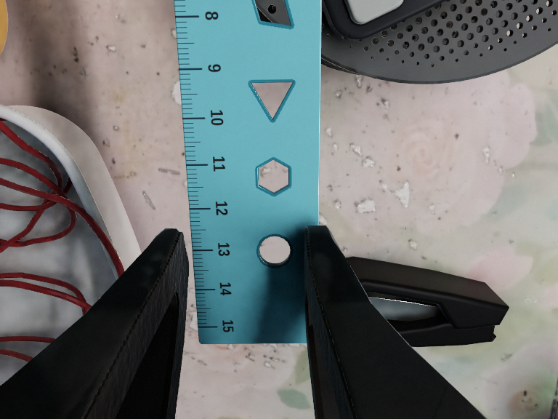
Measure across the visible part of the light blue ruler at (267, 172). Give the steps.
True size ≈ 2.9 cm
Edge pixels: (186, 172), (319, 172)
Apparent size = 319 - 186 = 133 px
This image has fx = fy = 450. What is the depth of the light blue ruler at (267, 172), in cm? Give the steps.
Depth = focal length · true size / apparent size = 450 · 2.9 / 133 = 9.8 cm
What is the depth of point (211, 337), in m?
0.110
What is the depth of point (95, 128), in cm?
25.7
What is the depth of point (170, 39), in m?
0.243
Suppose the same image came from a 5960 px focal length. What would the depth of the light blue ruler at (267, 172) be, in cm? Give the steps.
Depth = focal length · true size / apparent size = 5960 · 2.9 / 133 = 130.0 cm
